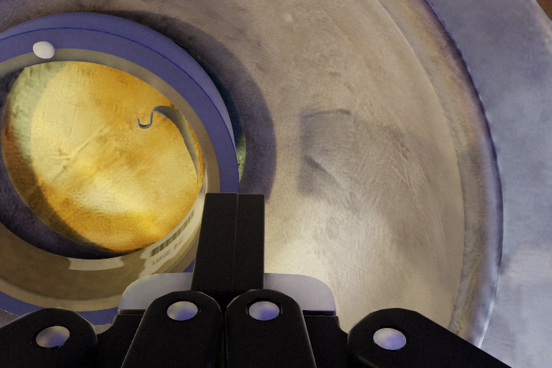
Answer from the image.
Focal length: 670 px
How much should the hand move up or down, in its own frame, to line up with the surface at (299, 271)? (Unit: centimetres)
down by 5
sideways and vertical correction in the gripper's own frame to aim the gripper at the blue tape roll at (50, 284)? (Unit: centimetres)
left by 6; down by 5
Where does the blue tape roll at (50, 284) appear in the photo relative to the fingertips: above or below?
below
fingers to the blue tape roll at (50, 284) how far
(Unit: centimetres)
9
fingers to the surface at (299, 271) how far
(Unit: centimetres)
8
